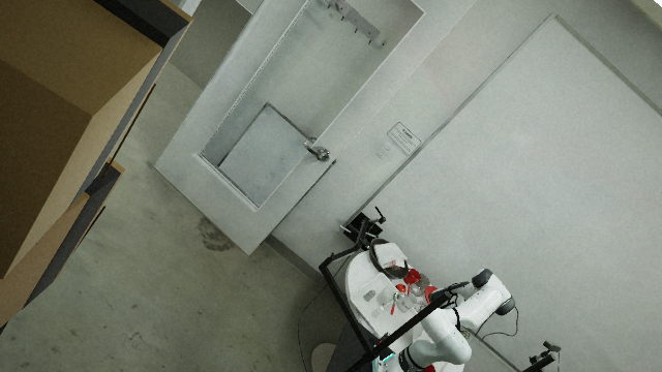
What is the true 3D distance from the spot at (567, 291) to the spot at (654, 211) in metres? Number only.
0.7

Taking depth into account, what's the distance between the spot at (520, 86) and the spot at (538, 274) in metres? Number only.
1.3

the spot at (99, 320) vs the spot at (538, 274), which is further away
spot at (538, 274)

